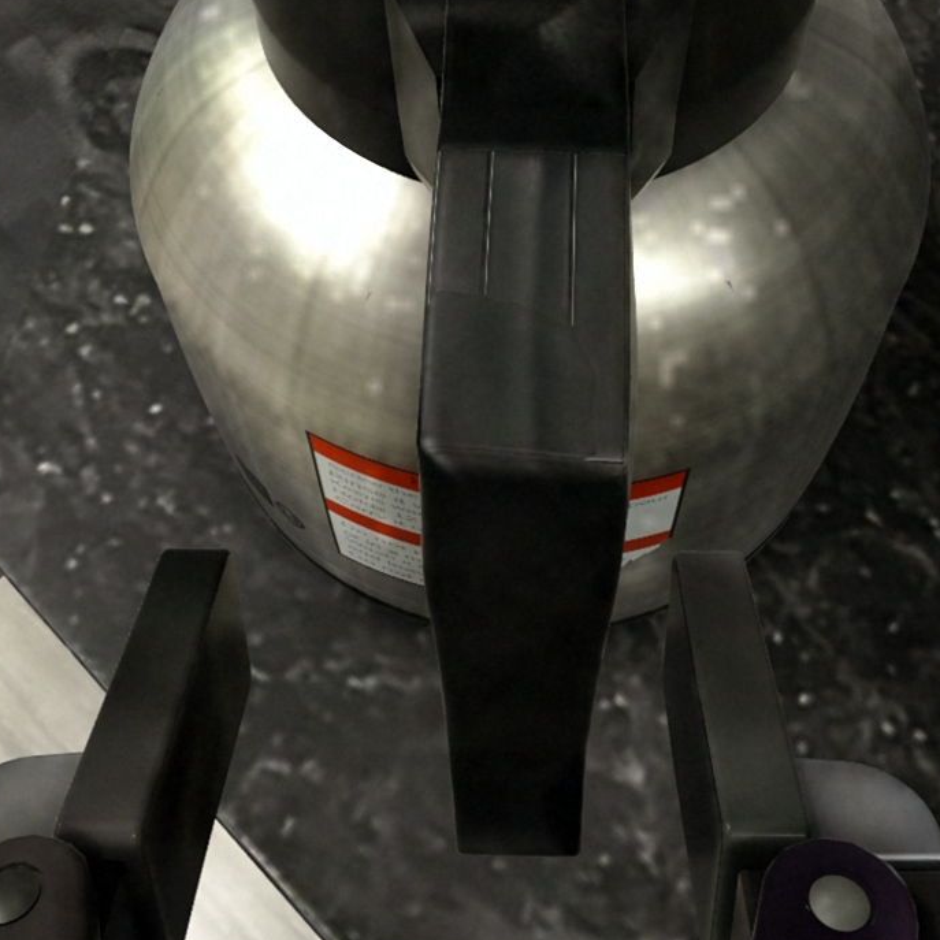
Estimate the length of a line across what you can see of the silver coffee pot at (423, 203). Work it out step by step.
Actual size ~ 13.9 cm
Edges: (148, 260), (914, 260)
Apparent size = 914 - 148 = 766 px
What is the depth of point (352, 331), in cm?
19.4
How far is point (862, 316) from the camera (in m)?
0.21
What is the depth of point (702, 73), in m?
0.18
